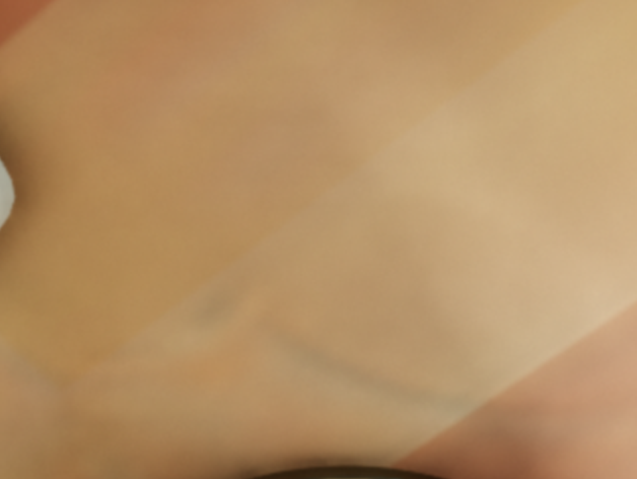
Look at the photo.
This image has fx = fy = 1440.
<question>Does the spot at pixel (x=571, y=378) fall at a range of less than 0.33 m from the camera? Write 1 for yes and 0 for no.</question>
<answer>1</answer>
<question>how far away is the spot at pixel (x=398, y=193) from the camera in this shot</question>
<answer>about 0.138 m</answer>
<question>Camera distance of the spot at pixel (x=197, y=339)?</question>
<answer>about 0.146 m</answer>
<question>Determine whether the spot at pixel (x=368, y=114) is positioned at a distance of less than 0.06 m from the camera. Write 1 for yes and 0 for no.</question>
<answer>0</answer>
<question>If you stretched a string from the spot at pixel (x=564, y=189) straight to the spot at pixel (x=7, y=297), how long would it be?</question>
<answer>about 0.056 m</answer>
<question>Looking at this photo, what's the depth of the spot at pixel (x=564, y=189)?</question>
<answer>about 0.137 m</answer>
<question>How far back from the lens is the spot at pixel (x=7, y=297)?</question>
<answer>about 0.144 m</answer>
